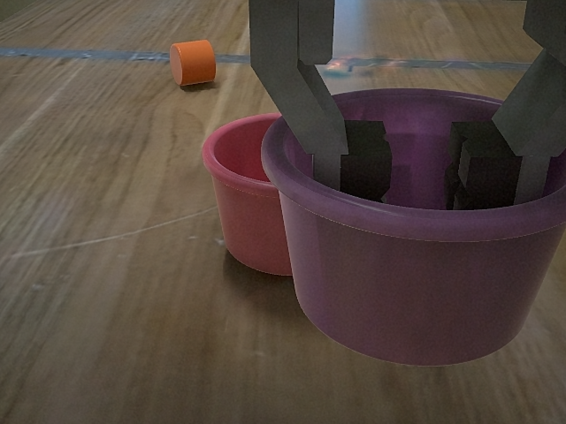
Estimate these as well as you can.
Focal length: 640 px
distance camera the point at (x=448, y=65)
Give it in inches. 18.7 inches
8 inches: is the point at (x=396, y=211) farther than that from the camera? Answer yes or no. no
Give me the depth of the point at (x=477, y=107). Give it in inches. 5.7 inches
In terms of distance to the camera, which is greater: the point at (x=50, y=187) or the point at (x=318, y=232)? the point at (x=50, y=187)
